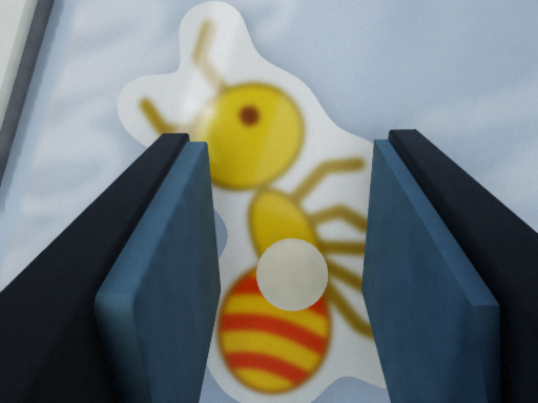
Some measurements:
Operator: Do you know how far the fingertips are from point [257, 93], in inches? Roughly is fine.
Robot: 1 in.
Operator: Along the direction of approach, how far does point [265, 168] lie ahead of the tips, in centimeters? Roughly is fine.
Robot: 1 cm.
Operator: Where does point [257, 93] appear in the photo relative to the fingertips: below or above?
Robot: Above.
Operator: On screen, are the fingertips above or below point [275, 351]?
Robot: Above.
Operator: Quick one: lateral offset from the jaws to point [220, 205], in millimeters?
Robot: Left 12 mm.
